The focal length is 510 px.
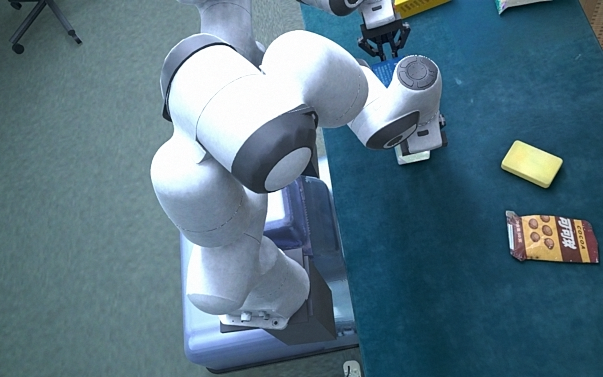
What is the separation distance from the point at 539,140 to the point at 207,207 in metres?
0.890

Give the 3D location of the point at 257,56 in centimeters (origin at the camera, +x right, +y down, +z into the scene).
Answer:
(-9.7, -29.3, 113.4)

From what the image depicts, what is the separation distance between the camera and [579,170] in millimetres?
1144

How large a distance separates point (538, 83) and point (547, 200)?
0.314m

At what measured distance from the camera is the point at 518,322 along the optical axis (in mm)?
1039

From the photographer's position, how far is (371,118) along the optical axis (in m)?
0.891

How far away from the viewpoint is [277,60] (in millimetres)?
606

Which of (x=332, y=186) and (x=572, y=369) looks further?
(x=332, y=186)

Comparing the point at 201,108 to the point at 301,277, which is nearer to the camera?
the point at 201,108

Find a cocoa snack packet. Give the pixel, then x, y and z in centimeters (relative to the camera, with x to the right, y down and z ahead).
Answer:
(543, 241), at (50.8, 11.1, 107.3)

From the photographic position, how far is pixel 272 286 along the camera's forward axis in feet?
3.269

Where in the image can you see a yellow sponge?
(530, 165)

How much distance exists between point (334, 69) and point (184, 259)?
120.1 cm

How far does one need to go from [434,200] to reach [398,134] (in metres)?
0.350

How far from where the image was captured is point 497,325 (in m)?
1.045

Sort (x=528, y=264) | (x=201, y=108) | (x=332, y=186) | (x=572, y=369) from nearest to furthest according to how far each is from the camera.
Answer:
(x=201, y=108), (x=572, y=369), (x=528, y=264), (x=332, y=186)

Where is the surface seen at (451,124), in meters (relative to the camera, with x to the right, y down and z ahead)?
(0.370, -0.159, 1.266)

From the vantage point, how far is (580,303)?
1028 mm

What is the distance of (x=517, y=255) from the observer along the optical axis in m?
1.084
